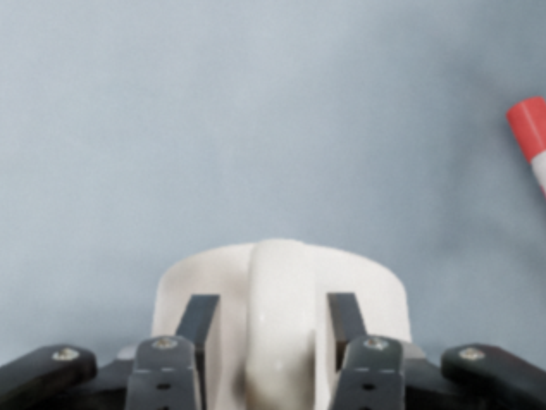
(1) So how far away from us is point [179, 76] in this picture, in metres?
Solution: ~0.355 m
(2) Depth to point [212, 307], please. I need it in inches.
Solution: ~7.5 in
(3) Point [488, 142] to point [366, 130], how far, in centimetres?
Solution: ~5.5 cm
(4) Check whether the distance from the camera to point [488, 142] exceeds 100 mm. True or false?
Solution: true
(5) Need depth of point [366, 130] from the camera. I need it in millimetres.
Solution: ~347 mm
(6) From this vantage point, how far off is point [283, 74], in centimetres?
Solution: ~35.7 cm
